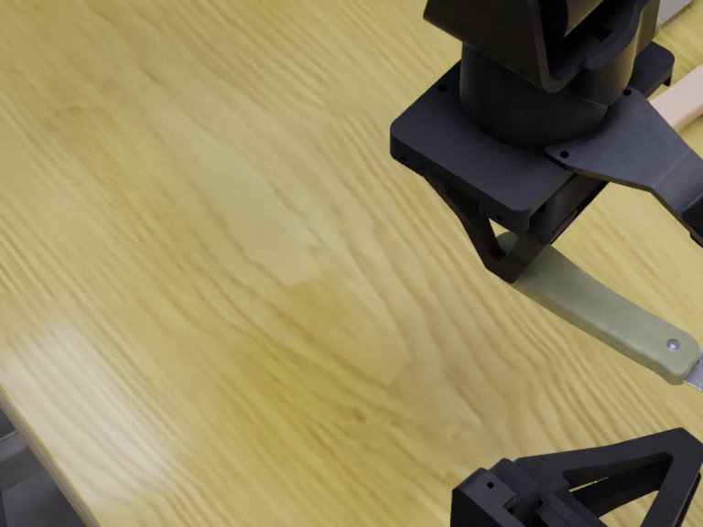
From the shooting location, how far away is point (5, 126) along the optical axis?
1.080 meters

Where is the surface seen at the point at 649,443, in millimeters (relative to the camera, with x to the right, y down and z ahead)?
(114, 69, 796)

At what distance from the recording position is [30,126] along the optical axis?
3.543ft

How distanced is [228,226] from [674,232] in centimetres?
22.2

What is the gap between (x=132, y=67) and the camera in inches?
43.51

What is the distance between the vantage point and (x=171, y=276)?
101.8cm

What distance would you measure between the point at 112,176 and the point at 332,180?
0.113m

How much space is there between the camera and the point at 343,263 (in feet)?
3.353

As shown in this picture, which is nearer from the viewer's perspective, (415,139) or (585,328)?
(415,139)

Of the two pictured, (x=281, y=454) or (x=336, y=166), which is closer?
(x=281, y=454)

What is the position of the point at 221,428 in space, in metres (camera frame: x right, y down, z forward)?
(-0.060, 0.077, 0.963)

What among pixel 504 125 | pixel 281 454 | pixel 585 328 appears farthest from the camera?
pixel 281 454

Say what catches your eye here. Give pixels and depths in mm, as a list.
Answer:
- green folding knife [557, 293]: 854 mm

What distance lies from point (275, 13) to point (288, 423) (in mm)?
267

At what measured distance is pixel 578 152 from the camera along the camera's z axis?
76.9 centimetres

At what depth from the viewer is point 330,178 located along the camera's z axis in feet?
3.464

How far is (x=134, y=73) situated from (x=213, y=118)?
54mm

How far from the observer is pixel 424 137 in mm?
778
